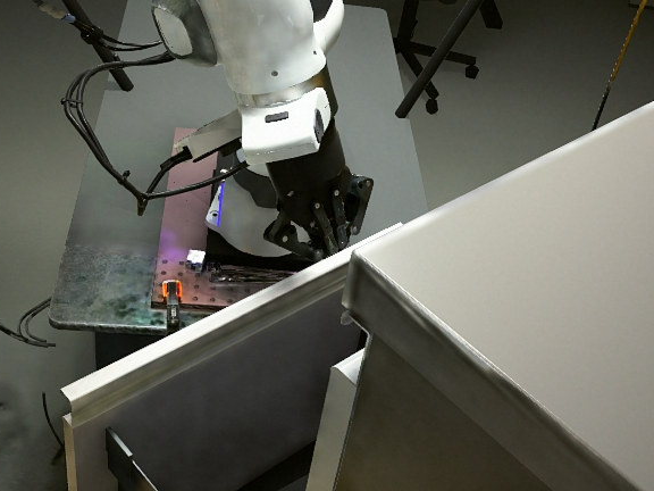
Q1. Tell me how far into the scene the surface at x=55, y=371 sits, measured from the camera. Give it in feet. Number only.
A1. 7.4

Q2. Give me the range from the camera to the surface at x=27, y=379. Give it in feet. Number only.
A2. 7.3

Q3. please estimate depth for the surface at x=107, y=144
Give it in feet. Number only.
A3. 5.3

